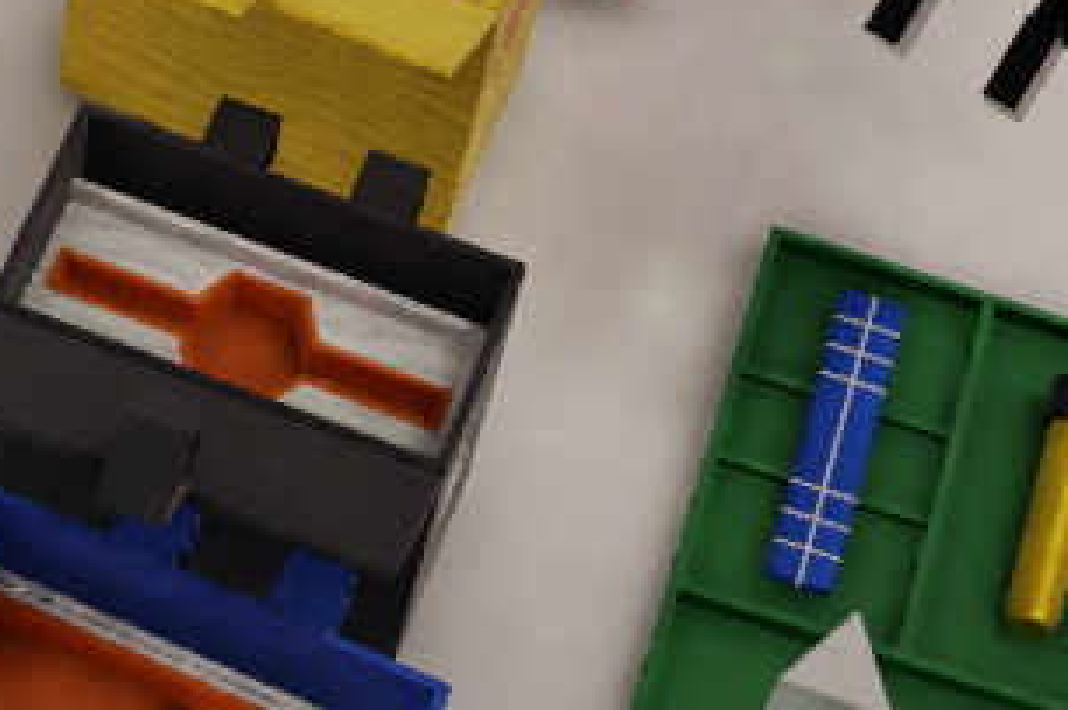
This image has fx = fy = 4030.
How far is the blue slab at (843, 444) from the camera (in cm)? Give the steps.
Actual size ≈ 1.6 cm
Edge pixels: (802, 432), (867, 451)
Apparent size = √((867 − 802)² + (451 − 432)²) = 68 px
Distance = focal length × actual size / apparent size = 4030 × 1.6 / 68 = 94.8 cm
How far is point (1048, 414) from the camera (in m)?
0.932
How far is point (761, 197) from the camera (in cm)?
97.7
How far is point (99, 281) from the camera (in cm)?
86.8
